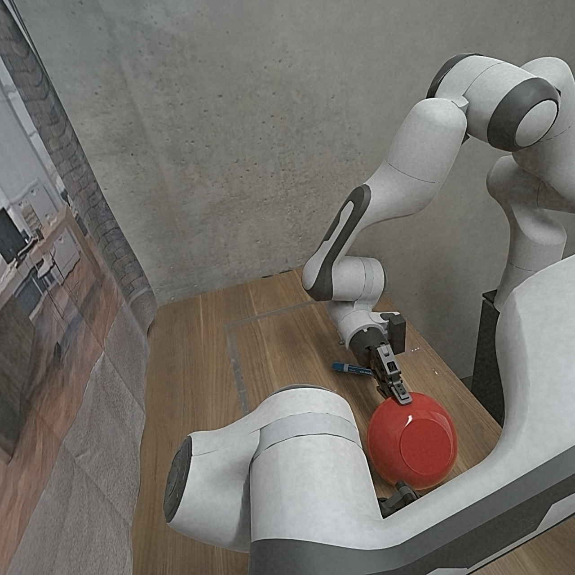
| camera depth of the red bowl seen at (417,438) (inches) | 25 |
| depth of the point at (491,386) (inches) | 45 |
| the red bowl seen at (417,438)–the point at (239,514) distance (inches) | 16 |
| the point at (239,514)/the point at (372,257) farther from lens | point at (372,257) |
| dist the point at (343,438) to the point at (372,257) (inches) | 47 |
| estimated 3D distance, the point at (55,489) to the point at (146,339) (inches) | 22 |
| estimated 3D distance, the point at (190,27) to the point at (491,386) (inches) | 51 |
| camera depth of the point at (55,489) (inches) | 18 |
